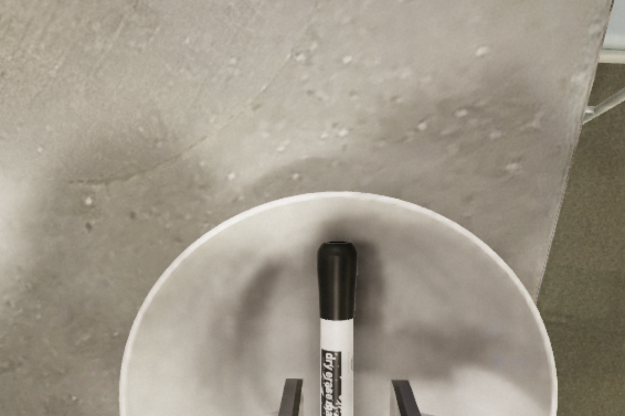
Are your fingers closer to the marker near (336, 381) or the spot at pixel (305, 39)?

The marker near (336, 381)

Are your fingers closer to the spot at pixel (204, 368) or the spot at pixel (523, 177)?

The spot at pixel (204, 368)

